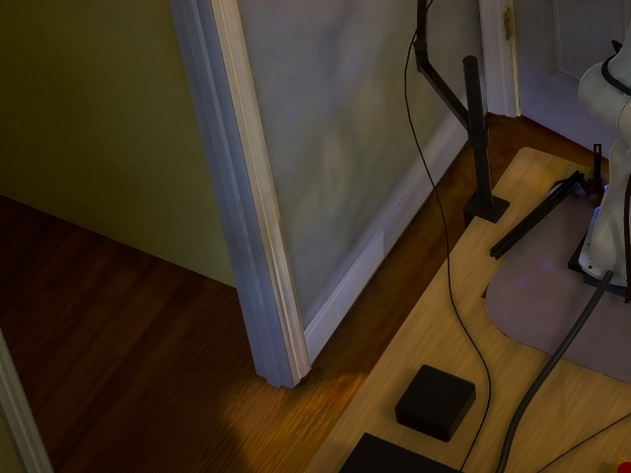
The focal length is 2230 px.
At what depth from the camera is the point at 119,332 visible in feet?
18.03

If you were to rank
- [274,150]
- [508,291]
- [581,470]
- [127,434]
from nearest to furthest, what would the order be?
[581,470] → [508,291] → [274,150] → [127,434]

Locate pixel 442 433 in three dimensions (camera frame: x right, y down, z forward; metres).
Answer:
(0.236, 0.366, 4.146)

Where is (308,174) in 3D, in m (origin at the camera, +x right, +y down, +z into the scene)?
(-0.017, -0.138, 5.003)

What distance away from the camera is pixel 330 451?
4189 mm

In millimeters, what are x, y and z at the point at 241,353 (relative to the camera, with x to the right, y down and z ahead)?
(-181, 284, 5409)

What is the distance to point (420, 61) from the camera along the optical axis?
4487mm

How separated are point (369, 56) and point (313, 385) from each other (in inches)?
32.05

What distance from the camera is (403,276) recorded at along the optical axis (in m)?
5.50

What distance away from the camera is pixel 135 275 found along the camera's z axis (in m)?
5.61

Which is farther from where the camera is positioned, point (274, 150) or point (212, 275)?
point (212, 275)

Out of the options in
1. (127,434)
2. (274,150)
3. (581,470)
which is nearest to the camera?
(581,470)

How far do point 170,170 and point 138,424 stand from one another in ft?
2.00

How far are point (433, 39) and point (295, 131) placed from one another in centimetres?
63.9

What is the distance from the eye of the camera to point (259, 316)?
16.806ft

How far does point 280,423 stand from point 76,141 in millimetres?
858

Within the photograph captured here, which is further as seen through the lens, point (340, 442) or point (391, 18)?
point (391, 18)

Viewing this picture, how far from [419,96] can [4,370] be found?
1632 millimetres

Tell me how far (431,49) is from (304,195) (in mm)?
589

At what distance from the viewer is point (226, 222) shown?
4.92 m

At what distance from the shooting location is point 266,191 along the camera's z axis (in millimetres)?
4828

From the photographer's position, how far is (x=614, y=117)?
4.12m

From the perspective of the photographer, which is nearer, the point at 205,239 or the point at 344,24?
the point at 344,24
